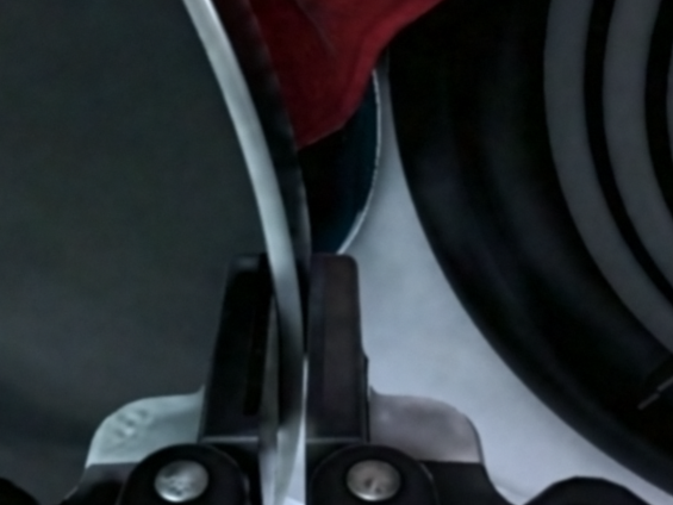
Taking depth into account, the point at (336, 86) and the point at (213, 141) are 52mm apart.
The estimated distance from the point at (564, 76) to the point at (521, 407) is 103mm.
From the lens, the point at (521, 407) is about 247mm away.
